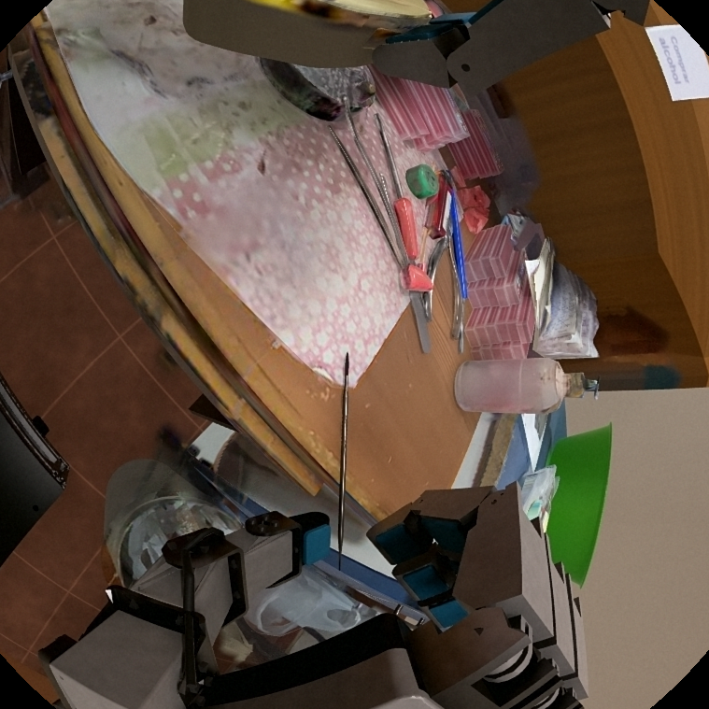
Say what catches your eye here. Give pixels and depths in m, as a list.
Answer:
- plastic liquid bottle (472, 392): 0.263 m
- pink tooth box (517, 270): 0.285 m

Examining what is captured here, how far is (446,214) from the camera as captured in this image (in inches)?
10.46

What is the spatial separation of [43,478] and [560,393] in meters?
0.62

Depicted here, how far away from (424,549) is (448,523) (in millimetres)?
42

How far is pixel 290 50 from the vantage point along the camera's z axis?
74 millimetres

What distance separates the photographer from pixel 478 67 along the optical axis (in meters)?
0.07

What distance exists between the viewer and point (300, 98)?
0.15 metres

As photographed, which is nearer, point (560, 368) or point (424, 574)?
point (424, 574)

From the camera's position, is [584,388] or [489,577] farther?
[584,388]

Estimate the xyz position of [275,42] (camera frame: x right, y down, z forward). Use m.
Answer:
(-0.027, -0.105, 0.068)

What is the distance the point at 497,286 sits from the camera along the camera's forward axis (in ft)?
0.93

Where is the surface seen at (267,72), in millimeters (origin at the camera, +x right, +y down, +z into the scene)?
(-54, -177, 140)

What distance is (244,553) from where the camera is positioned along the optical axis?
114mm

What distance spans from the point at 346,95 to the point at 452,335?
0.691 ft

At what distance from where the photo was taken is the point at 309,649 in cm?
6.9

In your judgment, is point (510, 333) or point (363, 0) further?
point (510, 333)

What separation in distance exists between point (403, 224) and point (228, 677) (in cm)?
27.3

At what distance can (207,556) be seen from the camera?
97 mm
